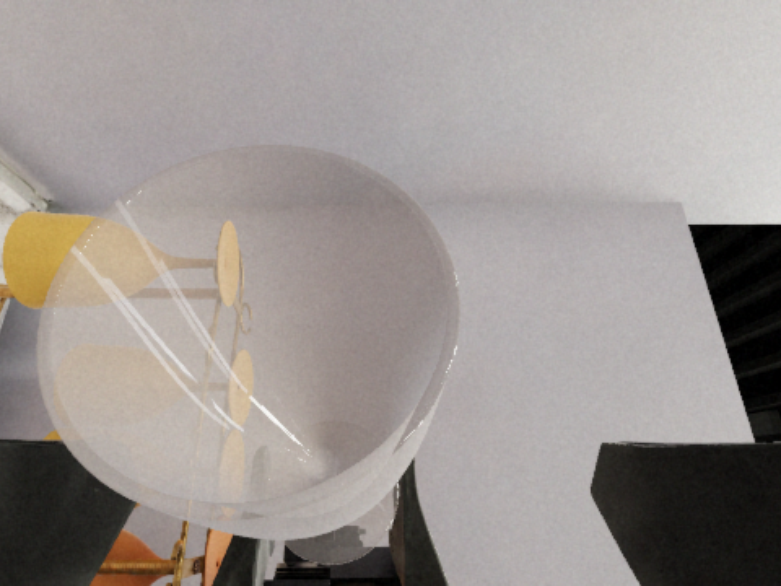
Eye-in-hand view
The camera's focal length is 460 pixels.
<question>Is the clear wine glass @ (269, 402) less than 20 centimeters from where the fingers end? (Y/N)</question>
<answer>Y</answer>
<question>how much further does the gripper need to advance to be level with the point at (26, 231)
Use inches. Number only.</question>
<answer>11.6</answer>
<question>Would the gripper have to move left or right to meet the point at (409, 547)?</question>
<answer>right</answer>
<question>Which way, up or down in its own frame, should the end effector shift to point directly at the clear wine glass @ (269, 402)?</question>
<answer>down</answer>
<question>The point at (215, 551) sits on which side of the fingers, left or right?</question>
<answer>left</answer>
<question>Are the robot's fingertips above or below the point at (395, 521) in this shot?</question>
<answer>above</answer>
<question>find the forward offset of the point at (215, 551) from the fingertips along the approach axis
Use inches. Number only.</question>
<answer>8.2</answer>
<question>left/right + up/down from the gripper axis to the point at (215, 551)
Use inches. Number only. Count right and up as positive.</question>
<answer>-4.9, -11.9</answer>
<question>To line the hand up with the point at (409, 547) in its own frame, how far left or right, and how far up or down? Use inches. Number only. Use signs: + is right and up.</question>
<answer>0.9, -6.2</answer>
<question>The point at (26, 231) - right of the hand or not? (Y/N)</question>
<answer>N</answer>
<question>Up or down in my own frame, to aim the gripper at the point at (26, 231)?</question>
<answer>down</answer>
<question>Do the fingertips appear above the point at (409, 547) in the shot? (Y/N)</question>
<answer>Y</answer>
